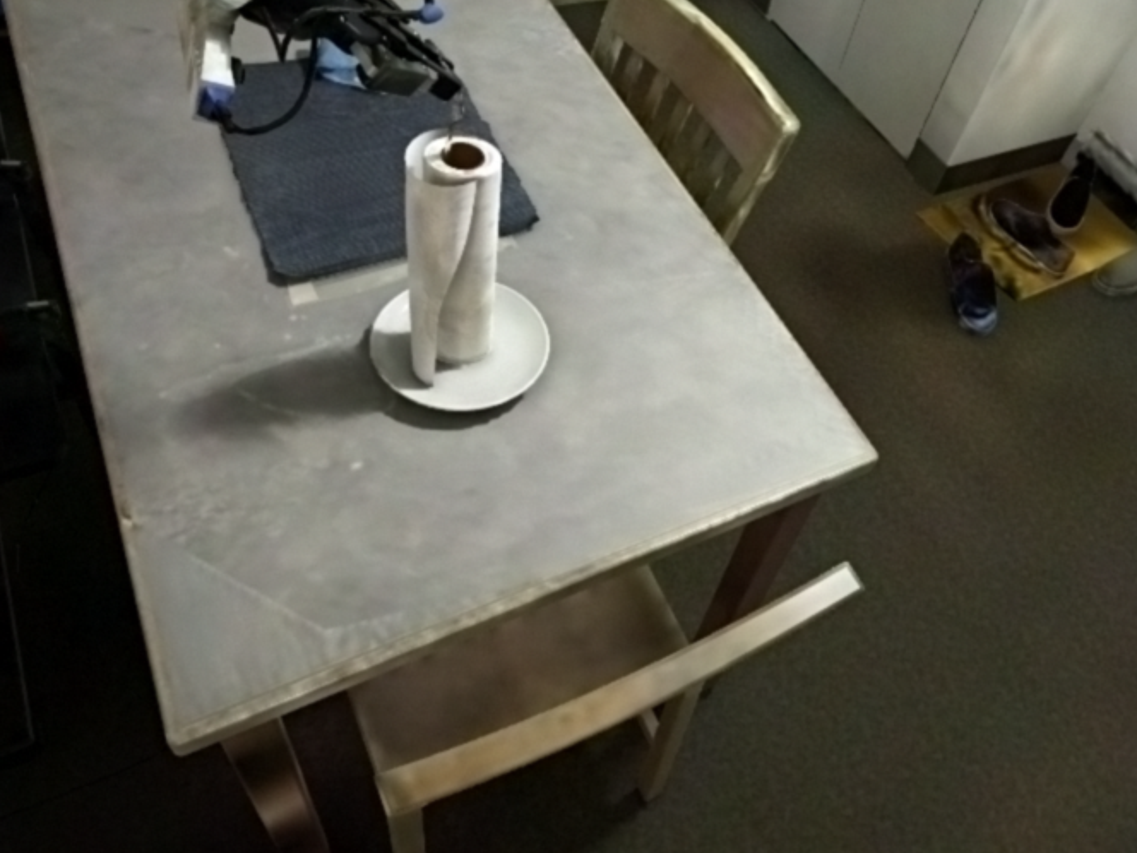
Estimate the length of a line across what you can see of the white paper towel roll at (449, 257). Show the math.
True span ≈ 8.6 cm
Edges: (407, 257), (496, 257)
Span in pixels = 496 - 407 = 89 px
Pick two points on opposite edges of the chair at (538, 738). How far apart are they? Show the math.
True span ≈ 34.2 cm
Edges: (383, 803), (796, 631)
Span in pixels = √((796 - 383)² + (803 - 631)²) = 447 px
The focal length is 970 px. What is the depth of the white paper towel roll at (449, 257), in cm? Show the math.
Distance = focal length · true span / span in pixels = 970 · 8.6 / 89 = 93.7 cm
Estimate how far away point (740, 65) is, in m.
1.38
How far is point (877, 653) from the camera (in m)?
1.80
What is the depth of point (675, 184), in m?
1.38
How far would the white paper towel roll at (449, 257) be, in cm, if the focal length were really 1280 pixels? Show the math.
Distance = focal length · true span / span in pixels = 1280 · 8.6 / 89 = 123.7 cm
